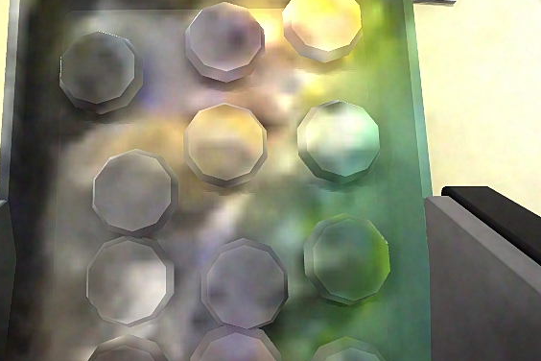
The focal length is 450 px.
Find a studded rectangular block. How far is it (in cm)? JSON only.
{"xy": [133, 276], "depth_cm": 6.6}
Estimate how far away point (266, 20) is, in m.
0.080
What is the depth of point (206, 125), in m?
0.069
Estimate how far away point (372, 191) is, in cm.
7.5
